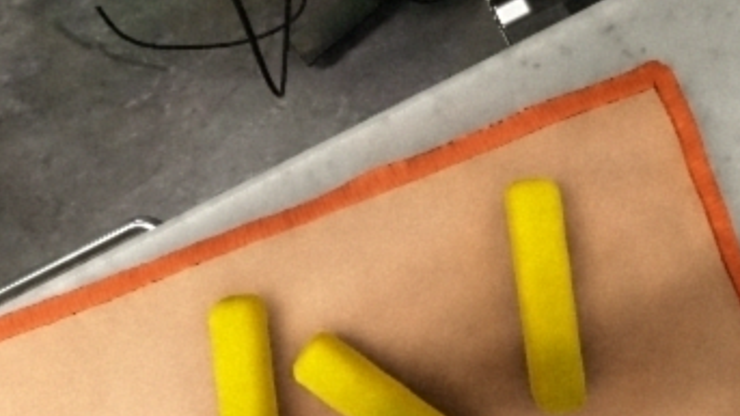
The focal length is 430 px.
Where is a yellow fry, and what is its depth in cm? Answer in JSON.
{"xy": [538, 307], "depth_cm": 9.5}
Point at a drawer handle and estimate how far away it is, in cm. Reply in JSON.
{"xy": [145, 223], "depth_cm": 21.8}
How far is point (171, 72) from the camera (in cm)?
97.7
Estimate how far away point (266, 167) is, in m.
0.99
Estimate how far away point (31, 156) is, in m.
0.99
